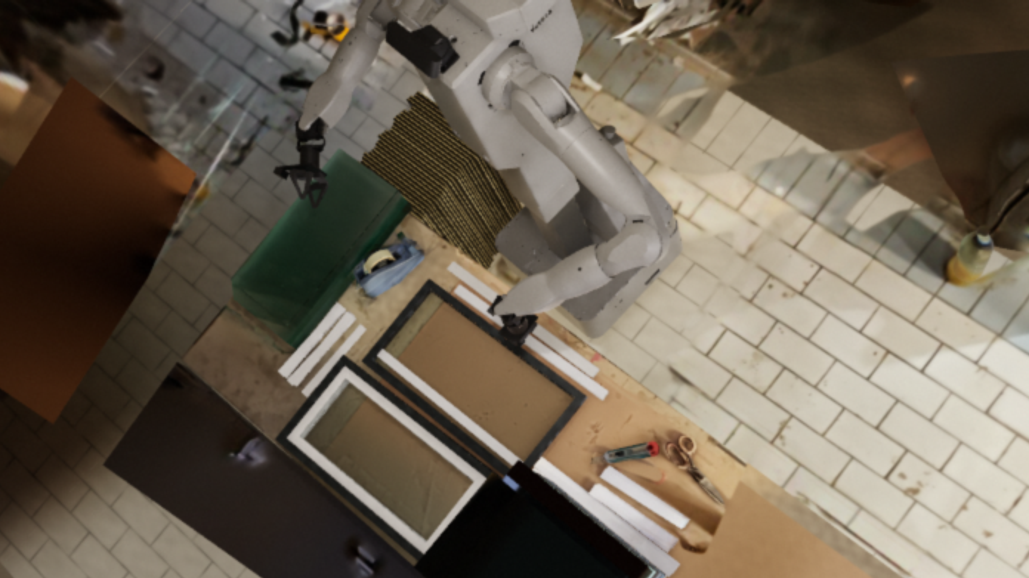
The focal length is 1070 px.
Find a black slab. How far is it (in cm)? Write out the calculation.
Pixel: (549, 497)
Edge pixels: (513, 466), (641, 573)
Apparent size = sqrt((641 - 513)^2 + (573 - 466)^2) = 167 px
True size ≈ 41.0 cm
Distance = focal length * true size / apparent size = 1070 * 41.0 / 167 = 262.7 cm
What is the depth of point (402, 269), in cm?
319.7
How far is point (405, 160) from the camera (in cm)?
362.2
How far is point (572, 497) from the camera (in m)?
2.913
